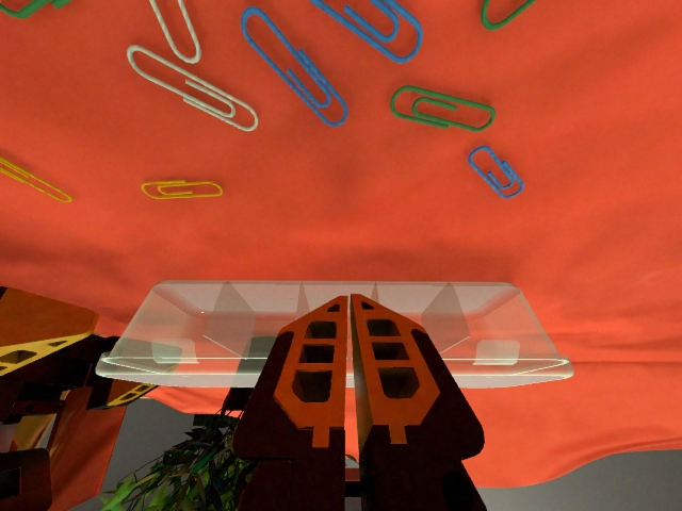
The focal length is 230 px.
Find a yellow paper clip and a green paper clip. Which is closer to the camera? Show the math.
Yellow paper clip: at (184, 196), depth ≈ 10.2 cm
Green paper clip: at (442, 96), depth ≈ 6.8 cm
Comparison: 6.8 < 10.2
Closer: green paper clip
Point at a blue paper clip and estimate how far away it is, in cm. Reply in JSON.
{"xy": [493, 157], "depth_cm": 8.5}
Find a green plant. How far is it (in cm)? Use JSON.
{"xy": [223, 490], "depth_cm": 21.3}
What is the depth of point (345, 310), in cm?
9.7
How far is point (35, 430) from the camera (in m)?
0.304
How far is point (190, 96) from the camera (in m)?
0.070
